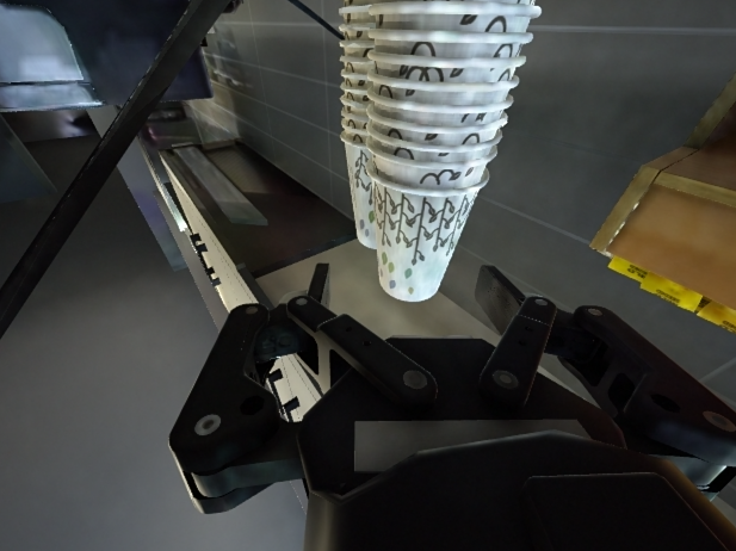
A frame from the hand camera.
[request] What is the true 3D distance from the cable seen at (298,2) to pixel (704,149) (meters)?
[reply] ~0.383 meters
[request] Which sits closer to the camera, pixel (661,22) or the cable seen at (298,2), in this frame?
[reply] Pixel (661,22) is nearer the lens.
[request] Which sits further from the lens, pixel (550,260) or pixel (482,289)?
[reply] Pixel (550,260) is farther.
[request] What depth does the camera see pixel (704,149) at (meters)?
[reply] Estimated at 0.163 meters.
[request] Is pixel (638,298) more in the foreground than pixel (228,351)? (yes/no)
[reply] No
